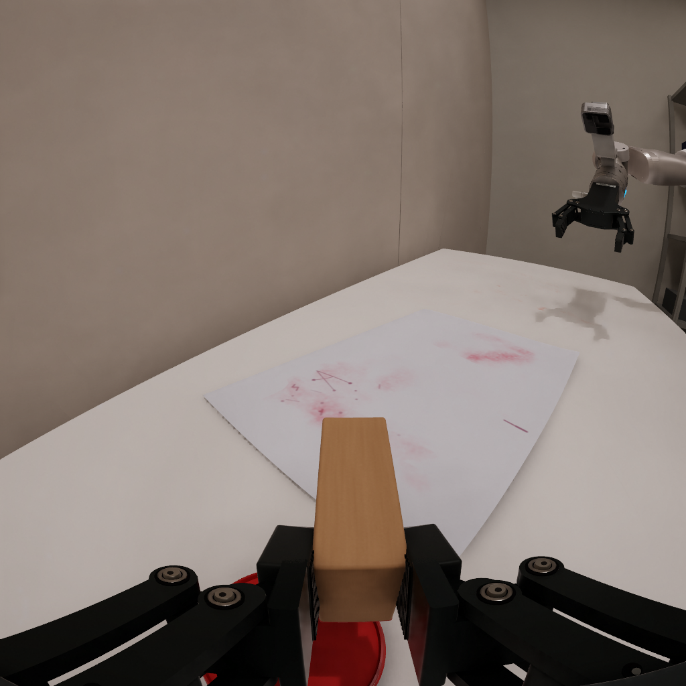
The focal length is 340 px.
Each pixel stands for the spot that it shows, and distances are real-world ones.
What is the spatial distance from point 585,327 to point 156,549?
0.506 metres

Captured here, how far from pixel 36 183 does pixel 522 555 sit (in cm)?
35.8

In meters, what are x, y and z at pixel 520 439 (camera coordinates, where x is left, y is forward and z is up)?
(-0.111, 0.191, -0.060)

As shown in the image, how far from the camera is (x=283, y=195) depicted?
0.379 metres

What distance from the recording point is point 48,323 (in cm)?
18.6

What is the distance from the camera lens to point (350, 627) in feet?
0.289

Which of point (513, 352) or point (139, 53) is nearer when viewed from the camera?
point (139, 53)

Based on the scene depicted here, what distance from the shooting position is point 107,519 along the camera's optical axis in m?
0.131

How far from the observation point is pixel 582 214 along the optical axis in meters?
0.350

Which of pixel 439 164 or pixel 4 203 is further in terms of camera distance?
pixel 439 164

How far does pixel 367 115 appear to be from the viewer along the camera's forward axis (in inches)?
19.30

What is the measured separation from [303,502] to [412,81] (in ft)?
2.709

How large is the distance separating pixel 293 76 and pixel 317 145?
0.334 ft

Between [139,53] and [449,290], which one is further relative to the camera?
[449,290]

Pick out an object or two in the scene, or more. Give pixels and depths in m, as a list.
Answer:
- wooden block (344, 574): 0.050 m

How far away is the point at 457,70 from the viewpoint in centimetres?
89.1

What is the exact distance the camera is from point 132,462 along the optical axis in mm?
172

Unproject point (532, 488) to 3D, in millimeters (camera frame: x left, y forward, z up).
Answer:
(-104, 157, -80)
